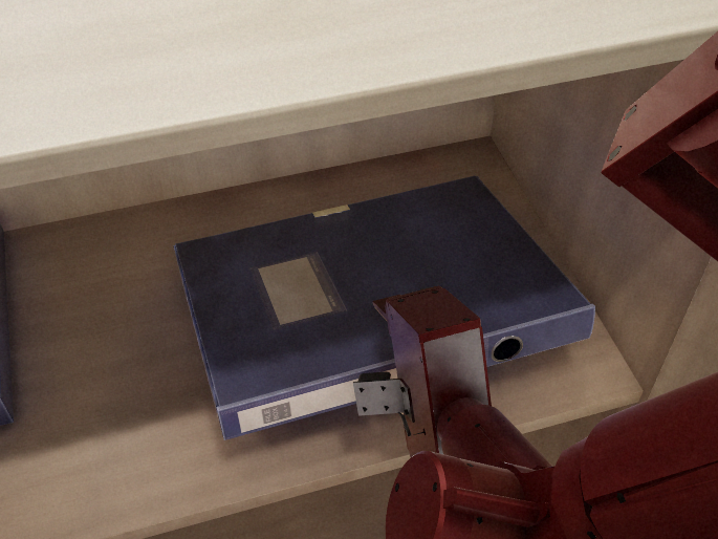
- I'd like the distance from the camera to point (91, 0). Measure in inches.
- approximately 18.2 in
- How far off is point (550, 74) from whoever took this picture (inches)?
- approximately 17.4 in
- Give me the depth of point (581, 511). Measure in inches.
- approximately 14.3 in
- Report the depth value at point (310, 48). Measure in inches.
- approximately 17.1 in
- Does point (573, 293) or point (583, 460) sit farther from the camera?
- point (573, 293)
